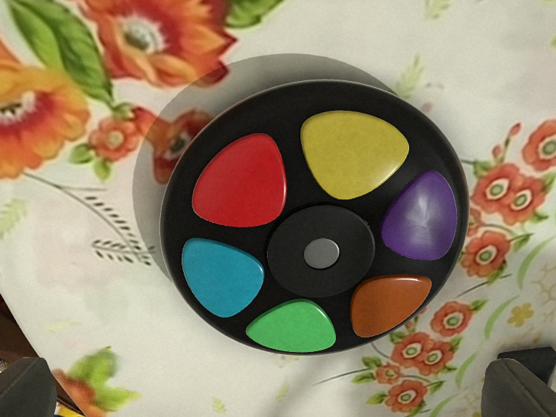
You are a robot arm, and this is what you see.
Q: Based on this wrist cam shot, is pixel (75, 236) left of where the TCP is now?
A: yes
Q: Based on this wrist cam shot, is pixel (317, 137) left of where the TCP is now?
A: no
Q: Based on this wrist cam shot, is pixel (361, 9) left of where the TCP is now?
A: no
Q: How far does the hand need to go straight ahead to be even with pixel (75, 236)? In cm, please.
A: approximately 14.1 cm
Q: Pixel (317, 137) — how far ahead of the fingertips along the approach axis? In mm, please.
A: approximately 125 mm
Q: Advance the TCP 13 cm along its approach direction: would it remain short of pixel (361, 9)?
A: yes
